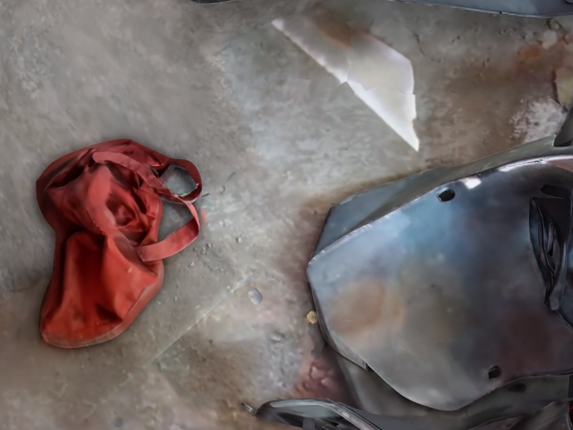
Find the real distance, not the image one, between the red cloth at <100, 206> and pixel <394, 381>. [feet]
Around 1.4 feet.
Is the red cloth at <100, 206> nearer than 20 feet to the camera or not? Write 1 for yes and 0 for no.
1
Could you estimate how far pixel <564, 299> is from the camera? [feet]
7.7 feet.
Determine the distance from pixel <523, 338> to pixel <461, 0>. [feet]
Approximately 1.4 feet.
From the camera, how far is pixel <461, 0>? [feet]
I'd estimate 7.6 feet.
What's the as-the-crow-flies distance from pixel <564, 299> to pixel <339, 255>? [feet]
I'd say 0.9 feet.
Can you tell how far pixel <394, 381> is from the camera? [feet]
About 7.7 feet from the camera.
